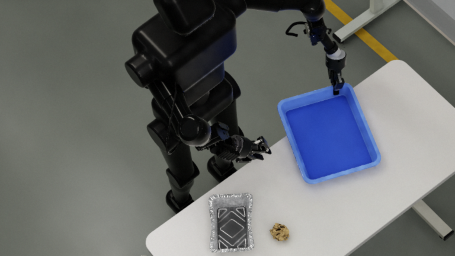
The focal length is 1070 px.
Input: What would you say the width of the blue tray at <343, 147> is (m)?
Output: 0.29 m
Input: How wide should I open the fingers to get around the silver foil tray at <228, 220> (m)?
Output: 0.14 m
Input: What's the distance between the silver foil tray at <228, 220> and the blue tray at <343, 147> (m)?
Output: 0.50 m
